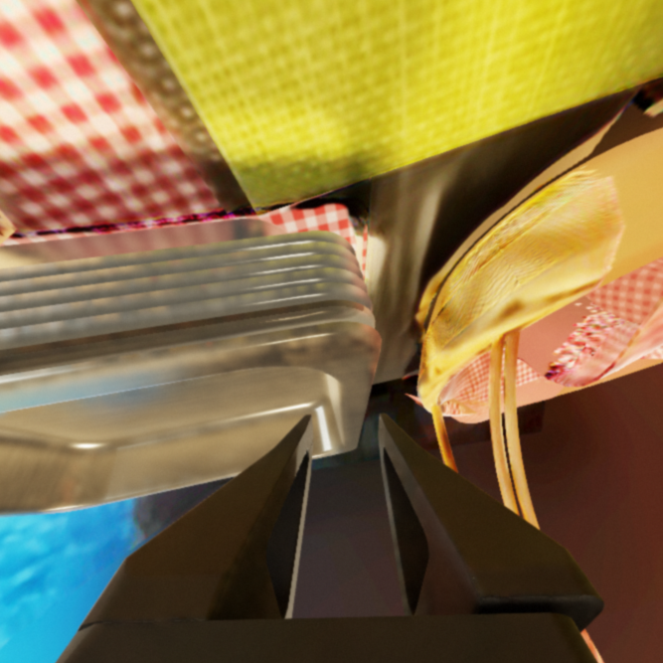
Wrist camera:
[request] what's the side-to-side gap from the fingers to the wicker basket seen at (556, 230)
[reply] 4 in right
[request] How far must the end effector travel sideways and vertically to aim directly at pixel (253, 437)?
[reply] 4 in left / 5 in down
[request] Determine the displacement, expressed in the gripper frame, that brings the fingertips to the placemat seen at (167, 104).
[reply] 3 in left / 5 in up / 2 in forward
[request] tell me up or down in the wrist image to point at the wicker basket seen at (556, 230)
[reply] up
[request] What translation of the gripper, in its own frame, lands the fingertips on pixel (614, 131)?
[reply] 6 in right / 5 in up / 3 in forward
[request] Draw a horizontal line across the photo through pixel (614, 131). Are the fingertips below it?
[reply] yes
